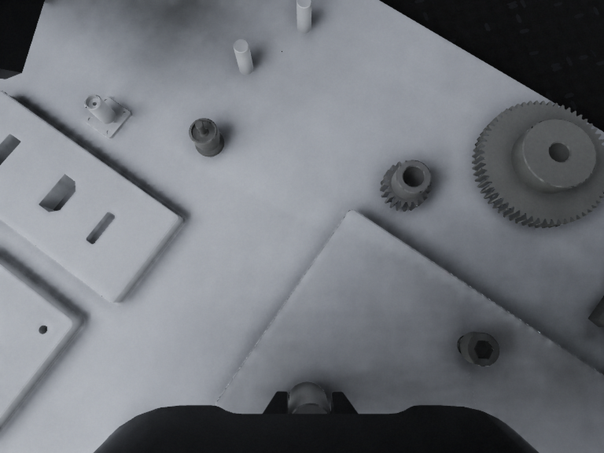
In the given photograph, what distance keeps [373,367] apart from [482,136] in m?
0.124

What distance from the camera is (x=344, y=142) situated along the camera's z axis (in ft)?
0.660

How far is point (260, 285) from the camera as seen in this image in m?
0.187

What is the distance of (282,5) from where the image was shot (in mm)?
217

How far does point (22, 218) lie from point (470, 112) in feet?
0.747

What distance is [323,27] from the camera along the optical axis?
0.703ft

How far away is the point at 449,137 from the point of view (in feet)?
0.661

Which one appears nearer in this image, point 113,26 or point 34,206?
point 34,206

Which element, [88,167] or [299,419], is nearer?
[299,419]

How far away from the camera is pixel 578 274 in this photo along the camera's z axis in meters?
0.188

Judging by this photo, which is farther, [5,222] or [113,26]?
[113,26]

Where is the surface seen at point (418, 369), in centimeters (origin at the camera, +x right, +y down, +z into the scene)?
(5.0, 6.1, 16.6)

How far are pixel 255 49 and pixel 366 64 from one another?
6.1 centimetres

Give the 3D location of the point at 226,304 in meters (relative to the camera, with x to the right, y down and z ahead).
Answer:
(-0.035, 0.037, 0.185)

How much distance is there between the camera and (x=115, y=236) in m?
0.183

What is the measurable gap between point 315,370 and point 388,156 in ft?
0.358

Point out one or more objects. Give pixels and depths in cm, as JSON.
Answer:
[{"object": "small bolt", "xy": [476, 348], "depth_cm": 15.8}, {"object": "large grey gear", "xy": [556, 158], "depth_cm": 18.8}, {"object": "small grey gear", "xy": [412, 171], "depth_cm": 18.3}]

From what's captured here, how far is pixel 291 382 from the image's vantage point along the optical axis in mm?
165
